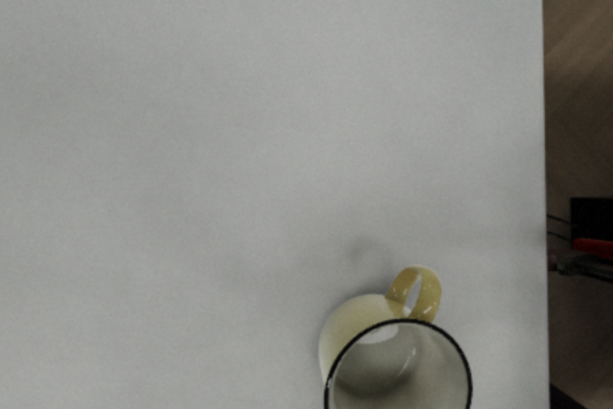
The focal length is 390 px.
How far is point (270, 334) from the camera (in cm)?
31.6
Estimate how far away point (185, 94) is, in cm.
30.2
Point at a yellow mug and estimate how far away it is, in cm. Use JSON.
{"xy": [399, 351], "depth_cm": 32.2}
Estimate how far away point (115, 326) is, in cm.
29.7
